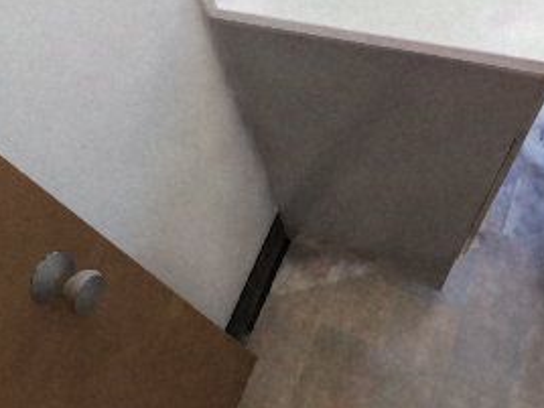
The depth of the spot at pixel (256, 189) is one hundred thirteen centimetres.
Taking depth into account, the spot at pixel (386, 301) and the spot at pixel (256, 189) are fifty-two centimetres apart.
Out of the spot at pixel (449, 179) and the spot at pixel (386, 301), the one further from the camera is the spot at pixel (386, 301).
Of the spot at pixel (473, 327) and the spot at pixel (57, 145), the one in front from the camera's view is the spot at pixel (57, 145).
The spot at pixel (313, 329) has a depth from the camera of one hundred thirty-four centimetres.
